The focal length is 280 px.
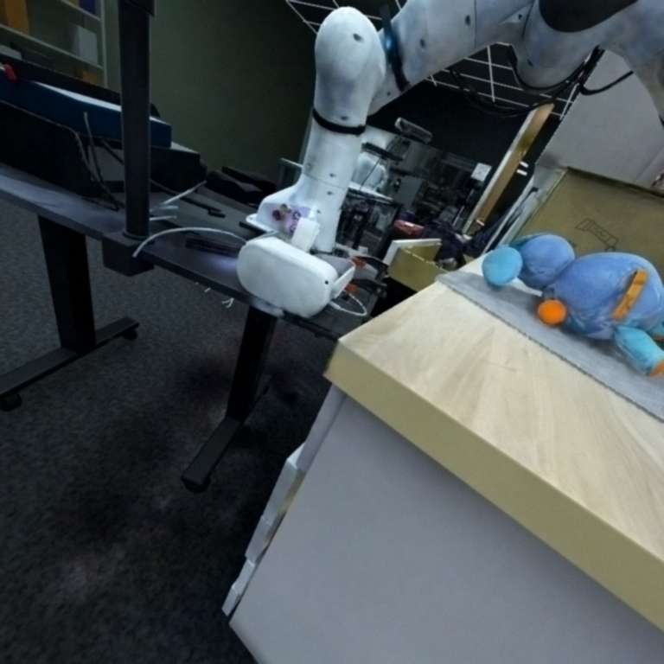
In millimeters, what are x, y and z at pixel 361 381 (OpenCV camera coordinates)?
(23, 38, 212)

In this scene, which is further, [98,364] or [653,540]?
[98,364]

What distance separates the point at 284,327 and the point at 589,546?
5.664 ft

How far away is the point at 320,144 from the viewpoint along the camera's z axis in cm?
55.2

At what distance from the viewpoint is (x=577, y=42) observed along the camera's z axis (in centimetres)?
38.9

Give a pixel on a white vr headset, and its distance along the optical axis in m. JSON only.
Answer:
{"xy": [266, 258], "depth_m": 0.421}

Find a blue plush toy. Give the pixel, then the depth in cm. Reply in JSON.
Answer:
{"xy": [574, 286], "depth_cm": 44.1}

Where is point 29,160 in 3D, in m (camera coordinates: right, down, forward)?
(-0.586, -0.333, 0.542)

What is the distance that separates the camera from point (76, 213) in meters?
0.488

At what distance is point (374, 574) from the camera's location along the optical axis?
0.981 feet

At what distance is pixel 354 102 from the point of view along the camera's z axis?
48.9 centimetres

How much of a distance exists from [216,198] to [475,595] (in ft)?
3.530

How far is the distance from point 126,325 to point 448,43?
1.392 meters

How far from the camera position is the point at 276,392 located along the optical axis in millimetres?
1322

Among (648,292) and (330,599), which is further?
(648,292)

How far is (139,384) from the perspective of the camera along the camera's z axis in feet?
3.631

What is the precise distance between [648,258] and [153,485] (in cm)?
159.9

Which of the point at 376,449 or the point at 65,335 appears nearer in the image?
the point at 376,449

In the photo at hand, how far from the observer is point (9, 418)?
856 mm
